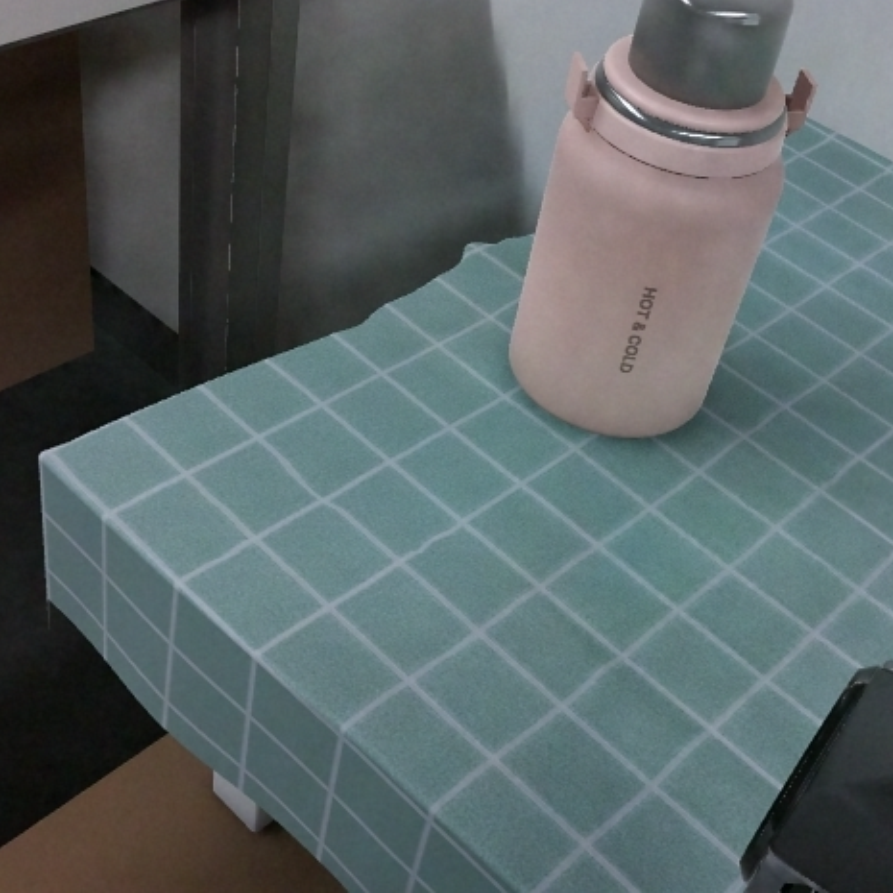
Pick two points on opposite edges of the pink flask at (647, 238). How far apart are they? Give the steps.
Physical size: about 10.2 cm
Edge pixels: (539, 215), (756, 263)
Size in the image = sqrt((756 - 539)^2 + (263 - 215)^2) = 222 px
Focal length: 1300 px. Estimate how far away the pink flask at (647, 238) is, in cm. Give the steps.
Depth = focal length * physical size / size in the image = 1300 * 10.2 / 222 = 59.7 cm
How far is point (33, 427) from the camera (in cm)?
160.8
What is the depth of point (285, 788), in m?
0.552
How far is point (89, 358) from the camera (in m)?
1.715
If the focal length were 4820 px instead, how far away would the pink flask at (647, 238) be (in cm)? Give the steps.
Depth = focal length * physical size / size in the image = 4820 * 10.2 / 222 = 221.5 cm
